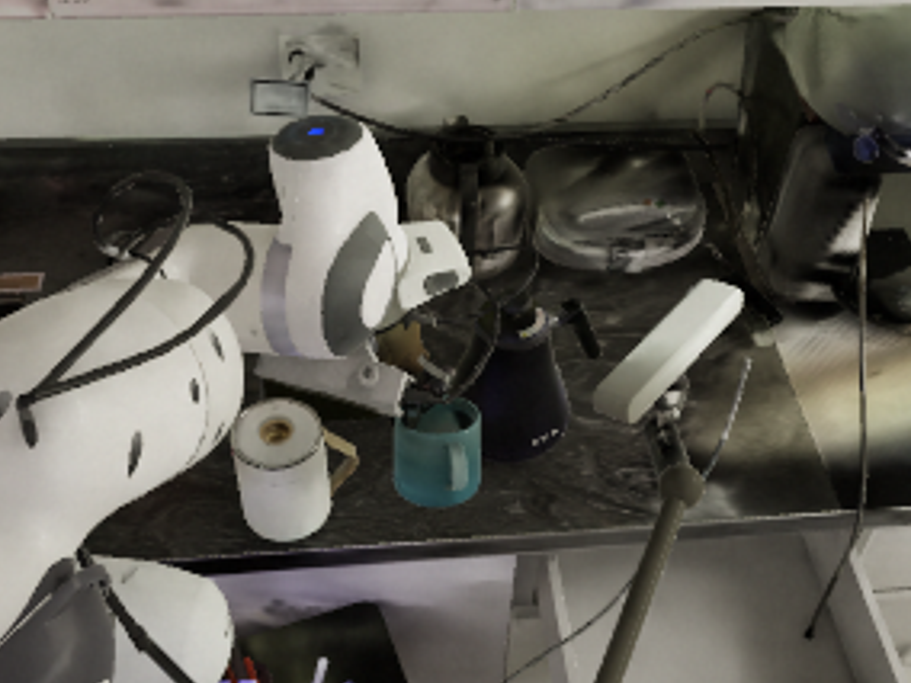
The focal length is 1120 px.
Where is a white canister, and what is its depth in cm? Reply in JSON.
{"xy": [306, 489], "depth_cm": 114.2}
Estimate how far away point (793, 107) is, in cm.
141.1
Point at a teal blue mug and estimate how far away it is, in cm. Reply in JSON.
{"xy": [441, 444], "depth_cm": 103.2}
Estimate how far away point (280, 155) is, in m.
0.80
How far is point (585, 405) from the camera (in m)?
1.35
